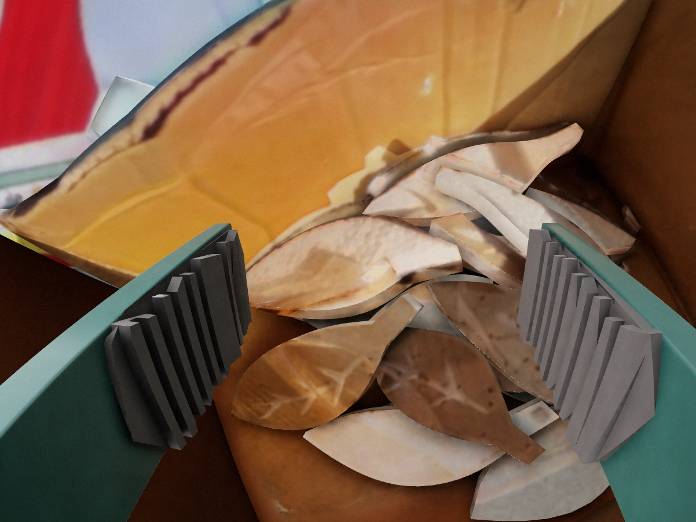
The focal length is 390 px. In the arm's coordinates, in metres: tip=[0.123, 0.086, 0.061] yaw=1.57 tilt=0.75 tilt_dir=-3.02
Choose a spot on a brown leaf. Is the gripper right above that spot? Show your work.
Brown leaf: pixel (289, 385)
Where the gripper would land: (411, 334)
Offset right in the image ≈ -0.056 m
Offset up in the image ≈ -0.022 m
Image right, in the arm's axes = (cos(yaw), sin(yaw)) = (cos(1.57), sin(1.57)) = (0.001, 1.000)
Image up, in the arm's axes = (-sin(yaw), cos(yaw)) = (-1.000, 0.001)
Move = offset right × image right + offset up × image up = -0.056 × (0.001, 1.000) + (-0.022) × (-1.000, 0.001) = (0.022, -0.056) m
Goal = tip + move = (0.123, 0.086) + (0.022, -0.056) = (0.145, 0.030) m
Distance to move = √(0.022² + (-0.056)²) = 0.060 m
Lined up (within 0.02 m)? 0.060 ≥ 0.02, so no
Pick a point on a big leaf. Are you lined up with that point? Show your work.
Big leaf: pixel (369, 267)
Where the gripper would land: (411, 334)
Offset right in the image ≈ -0.018 m
Offset up in the image ≈ 0.031 m
Image right, in the arm's axes = (cos(yaw), sin(yaw)) = (cos(1.57), sin(1.57)) = (0.001, 1.000)
Image up, in the arm's axes = (-sin(yaw), cos(yaw)) = (-1.000, 0.001)
Move = offset right × image right + offset up × image up = -0.018 × (0.001, 1.000) + 0.031 × (-1.000, 0.001) = (-0.031, -0.018) m
Goal = tip + move = (0.123, 0.086) + (-0.031, -0.018) = (0.092, 0.068) m
Distance to move = √((-0.031)² + (-0.018)²) = 0.036 m
Lined up (within 0.02 m)? 0.036 ≥ 0.02, so no
